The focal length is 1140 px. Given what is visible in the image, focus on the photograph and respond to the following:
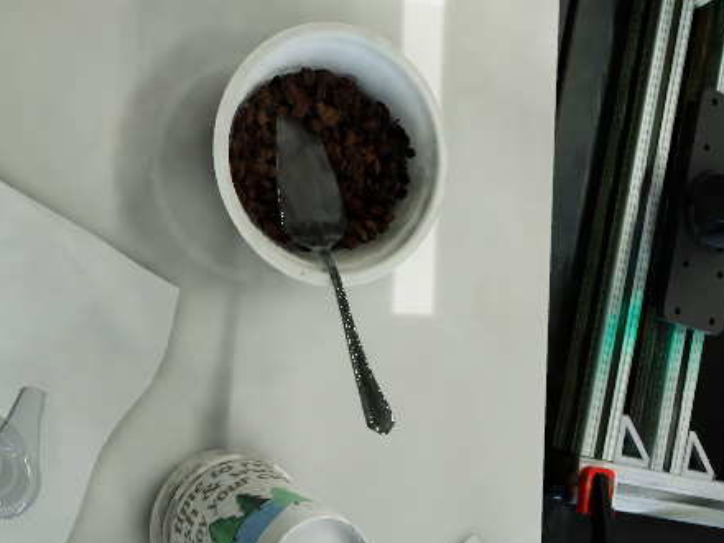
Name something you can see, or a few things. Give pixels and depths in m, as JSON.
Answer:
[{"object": "white bowl", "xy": [374, 71], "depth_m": 0.699}, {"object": "metal serving utensil", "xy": [318, 198], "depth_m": 0.691}]

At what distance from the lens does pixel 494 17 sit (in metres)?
0.79

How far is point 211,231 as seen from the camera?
693mm

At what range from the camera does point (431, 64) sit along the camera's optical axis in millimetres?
766

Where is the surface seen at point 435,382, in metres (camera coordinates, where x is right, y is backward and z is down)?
(0.050, -0.769, 0.075)

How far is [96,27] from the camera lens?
65.9 centimetres

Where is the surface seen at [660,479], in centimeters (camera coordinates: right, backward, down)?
(24.8, -94.0, 17.3)

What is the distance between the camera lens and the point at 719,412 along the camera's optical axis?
1.03m

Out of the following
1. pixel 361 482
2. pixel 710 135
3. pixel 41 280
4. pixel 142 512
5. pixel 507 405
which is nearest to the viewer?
pixel 41 280

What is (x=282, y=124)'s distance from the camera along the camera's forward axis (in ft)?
2.27

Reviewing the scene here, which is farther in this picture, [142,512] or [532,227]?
[532,227]

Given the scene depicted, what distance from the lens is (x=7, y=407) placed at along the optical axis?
63.4 cm

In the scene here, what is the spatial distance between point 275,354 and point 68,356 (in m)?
0.13

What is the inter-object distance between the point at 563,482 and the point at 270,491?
0.37m

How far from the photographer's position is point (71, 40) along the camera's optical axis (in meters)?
0.65

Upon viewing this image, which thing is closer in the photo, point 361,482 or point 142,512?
point 142,512

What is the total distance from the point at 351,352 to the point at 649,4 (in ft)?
1.60

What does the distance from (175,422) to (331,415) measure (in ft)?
0.34
